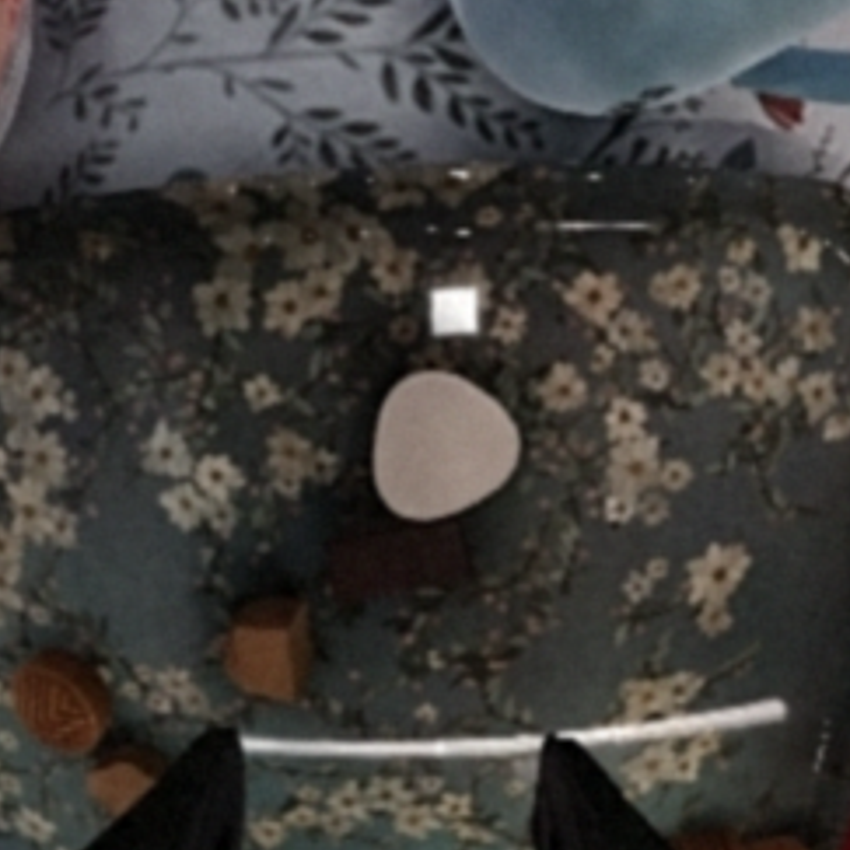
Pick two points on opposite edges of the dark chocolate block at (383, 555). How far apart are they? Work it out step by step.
Physical size ~ 3.2 cm
Edge pixels: (329, 566), (468, 539)
Apparent size = sqrt((468 - 329)**2 + (566 - 539)**2) = 142 px
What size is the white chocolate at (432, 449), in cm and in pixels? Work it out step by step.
Physical size ~ 3.3 cm
Edge pixels: (383, 499), (487, 395)
Apparent size = sqrt((487 - 383)**2 + (499 - 395)**2) = 147 px
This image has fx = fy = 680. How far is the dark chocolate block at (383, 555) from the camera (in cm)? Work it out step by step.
Distance from the camera = focal length * physical size / apparent size = 680 * 3.2 / 142 = 15.3 cm
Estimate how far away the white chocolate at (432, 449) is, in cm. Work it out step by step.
Distance from the camera = focal length * physical size / apparent size = 680 * 3.3 / 147 = 15.3 cm
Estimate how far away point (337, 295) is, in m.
0.16
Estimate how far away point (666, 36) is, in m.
0.09
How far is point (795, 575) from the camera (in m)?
0.17
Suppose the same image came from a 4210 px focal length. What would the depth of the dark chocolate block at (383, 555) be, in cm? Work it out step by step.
Distance from the camera = focal length * physical size / apparent size = 4210 * 3.2 / 142 = 94.9 cm
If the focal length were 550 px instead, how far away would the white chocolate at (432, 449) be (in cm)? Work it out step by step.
Distance from the camera = focal length * physical size / apparent size = 550 * 3.3 / 147 = 12.3 cm
